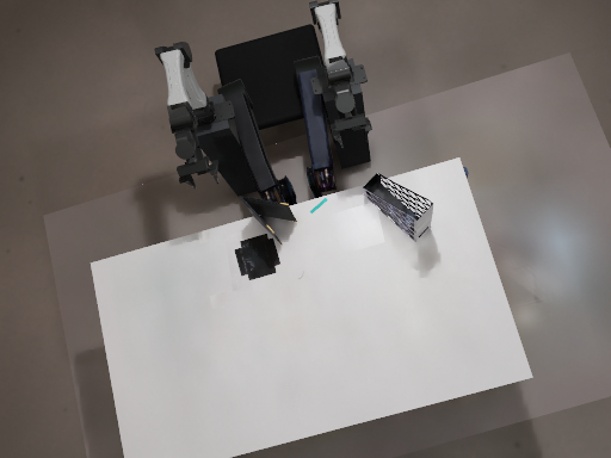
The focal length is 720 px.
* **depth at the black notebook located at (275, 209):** 2.40 metres.
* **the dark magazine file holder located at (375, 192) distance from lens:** 2.50 metres.
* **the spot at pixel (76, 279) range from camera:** 3.38 metres.
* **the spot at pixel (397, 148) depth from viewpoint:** 3.33 metres.
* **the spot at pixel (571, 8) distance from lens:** 3.38 metres.
